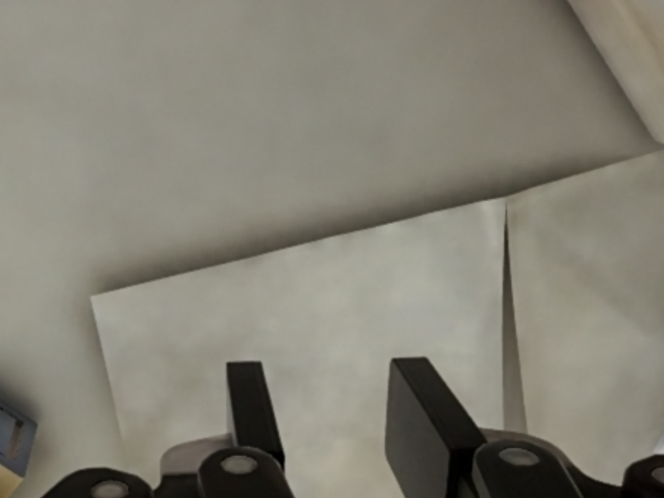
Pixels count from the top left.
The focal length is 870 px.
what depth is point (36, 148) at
Point (36, 148) sits about 22 cm away.
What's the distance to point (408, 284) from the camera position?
Point (408, 284) sits about 25 cm away.
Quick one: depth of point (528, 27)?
The depth is 24 cm.
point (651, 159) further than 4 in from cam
yep
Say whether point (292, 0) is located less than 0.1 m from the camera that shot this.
nope
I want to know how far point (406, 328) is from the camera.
It's 26 cm away.
